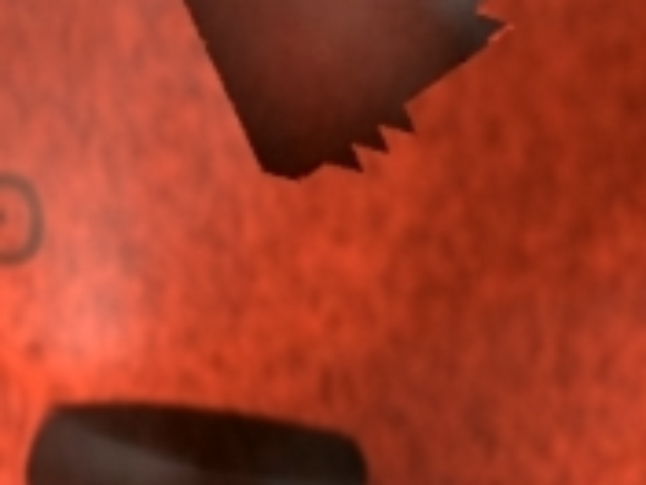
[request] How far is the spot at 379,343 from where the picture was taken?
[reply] Its depth is about 9cm.
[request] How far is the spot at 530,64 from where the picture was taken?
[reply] Its depth is about 8cm.
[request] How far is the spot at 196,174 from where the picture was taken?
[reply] Its depth is about 8cm.
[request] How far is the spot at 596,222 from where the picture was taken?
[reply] Its depth is about 8cm.
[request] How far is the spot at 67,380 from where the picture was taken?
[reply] Its depth is about 9cm.
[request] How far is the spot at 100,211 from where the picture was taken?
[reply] Its depth is about 8cm.
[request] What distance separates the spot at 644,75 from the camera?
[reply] It's roughly 8cm from the lens.
